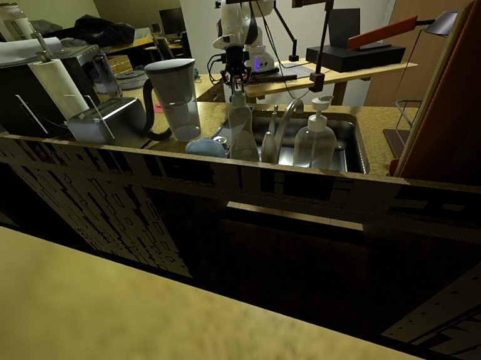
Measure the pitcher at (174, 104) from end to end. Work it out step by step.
Physical span: about 17.8 cm
Edges: (145, 107), (197, 102)
Span in the image = sqrt((197 - 145)^2 + (107 - 102)^2) = 52 px
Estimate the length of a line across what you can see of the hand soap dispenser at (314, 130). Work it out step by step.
Physical span: about 7.5 cm
Edges: (300, 129), (334, 133)
Span in the image = sqrt((334 - 300)^2 + (133 - 129)^2) = 34 px
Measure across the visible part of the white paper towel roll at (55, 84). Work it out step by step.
Physical span: about 9.9 cm
Edges: (46, 91), (69, 75)
Span in the image = sqrt((69 - 46)^2 + (91 - 75)^2) = 28 px
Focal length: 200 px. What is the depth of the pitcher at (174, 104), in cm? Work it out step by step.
Distance = focal length * physical span / span in the image = 200 * 17.8 / 52 = 68.5 cm
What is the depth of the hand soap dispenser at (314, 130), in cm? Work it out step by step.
Distance = focal length * physical span / span in the image = 200 * 7.5 / 34 = 44.1 cm
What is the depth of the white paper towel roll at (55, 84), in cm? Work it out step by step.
Distance = focal length * physical span / span in the image = 200 * 9.9 / 28 = 70.7 cm
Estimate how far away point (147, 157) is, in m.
0.597
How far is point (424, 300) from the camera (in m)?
0.619
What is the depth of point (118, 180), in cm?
69.1
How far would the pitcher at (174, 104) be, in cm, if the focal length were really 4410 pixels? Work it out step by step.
Distance = focal length * physical span / span in the image = 4410 * 17.8 / 52 = 1509.6 cm
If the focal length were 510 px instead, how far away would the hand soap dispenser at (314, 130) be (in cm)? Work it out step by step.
Distance = focal length * physical span / span in the image = 510 * 7.5 / 34 = 112.5 cm
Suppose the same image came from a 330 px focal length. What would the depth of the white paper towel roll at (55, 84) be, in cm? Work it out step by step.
Distance = focal length * physical span / span in the image = 330 * 9.9 / 28 = 116.7 cm
